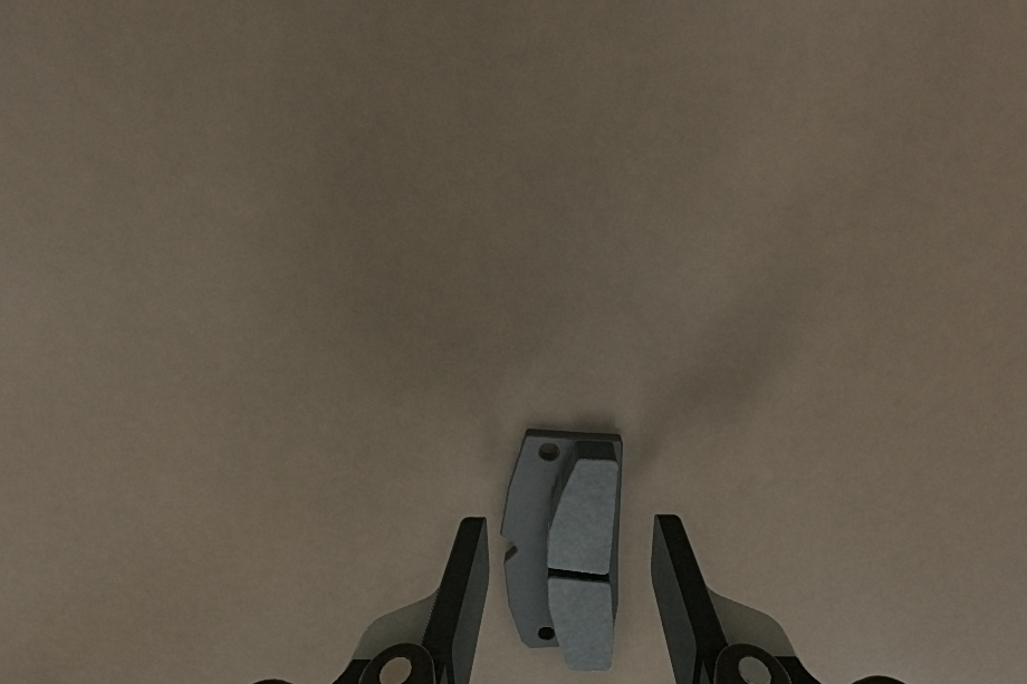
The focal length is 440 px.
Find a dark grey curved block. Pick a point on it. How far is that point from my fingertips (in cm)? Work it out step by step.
Where the fingertips would meet: at (570, 538), depth ~ 12.1 cm
Dark grey curved block: at (569, 585), depth ~ 14.1 cm
Ahead = object depth - fingertip depth = 14.1 - 12.1 = 2.0 cm
Right of the fingertips ~ 0.0 cm
Down from the fingertips ~ 2.5 cm
Distance = sqrt(ahead**2 + right**2 + down**2) = sqrt(2.0**2 + 0.0**2 + 2.5**2) = 3.2 cm
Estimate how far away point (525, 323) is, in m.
0.133
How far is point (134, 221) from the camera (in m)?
0.125
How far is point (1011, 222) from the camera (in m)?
0.123
